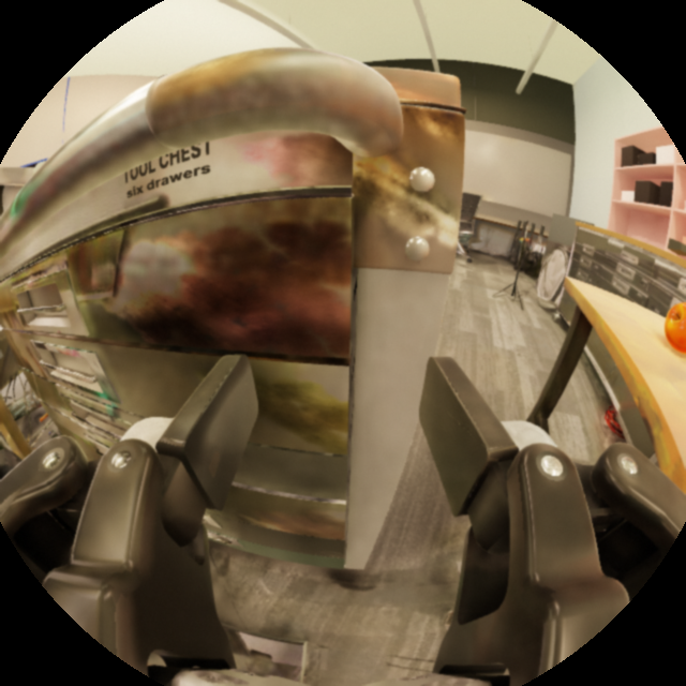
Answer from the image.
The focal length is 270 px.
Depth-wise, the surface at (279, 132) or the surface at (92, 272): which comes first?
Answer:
The surface at (279, 132), I think.
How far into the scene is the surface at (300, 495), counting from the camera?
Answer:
Looks like 22.1 cm.
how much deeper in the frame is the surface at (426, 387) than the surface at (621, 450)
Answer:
About 4.7 cm further away.
